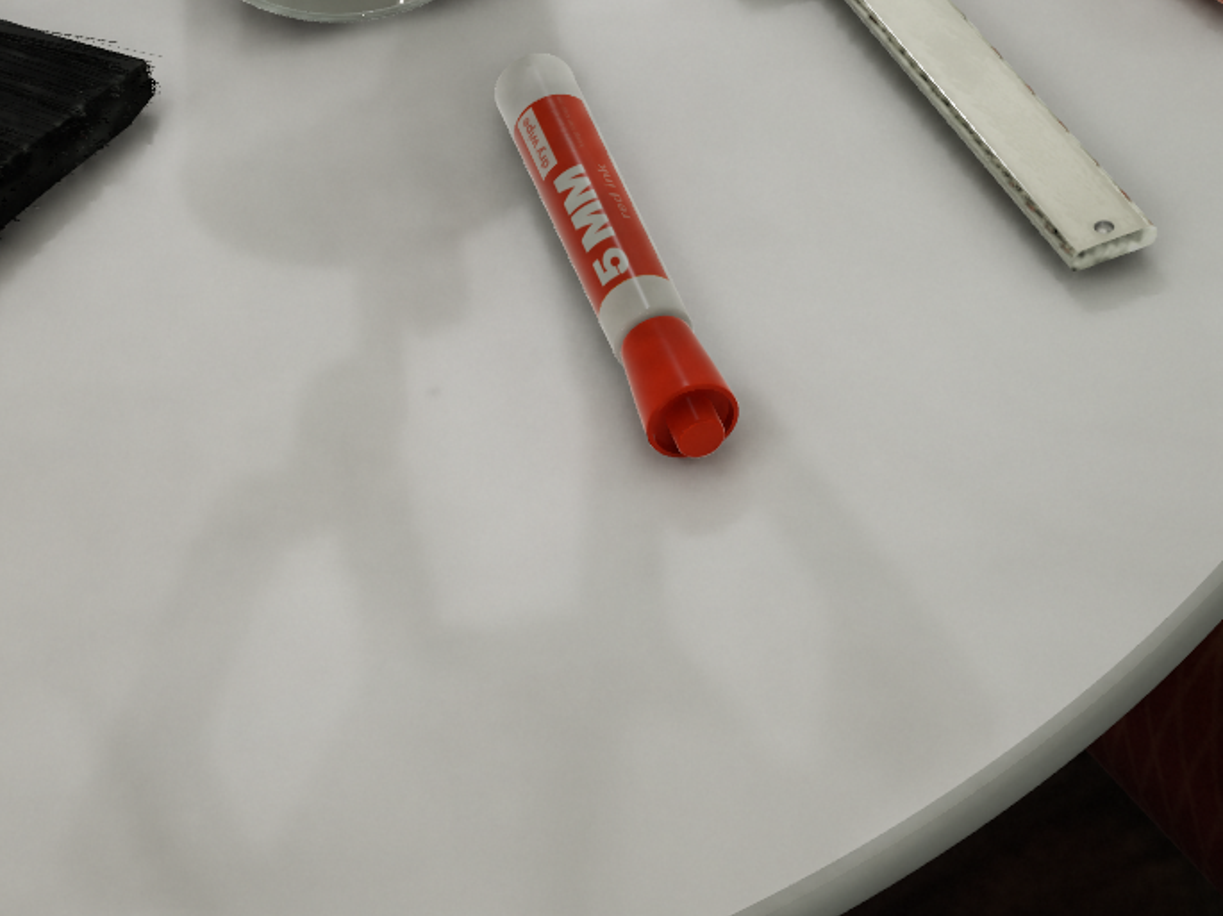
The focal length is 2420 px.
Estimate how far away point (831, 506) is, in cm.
44.8
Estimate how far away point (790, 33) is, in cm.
56.4
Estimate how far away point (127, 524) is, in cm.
46.8
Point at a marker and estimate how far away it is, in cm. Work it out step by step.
Location: (631, 277)
Edges: (552, 220), (626, 185)
Apparent span = √((626 - 552)² + (220 - 185)²) = 82 px
True span ≈ 1.7 cm
Depth = focal length · true span / apparent span = 2420 · 1.7 / 82 = 50.2 cm
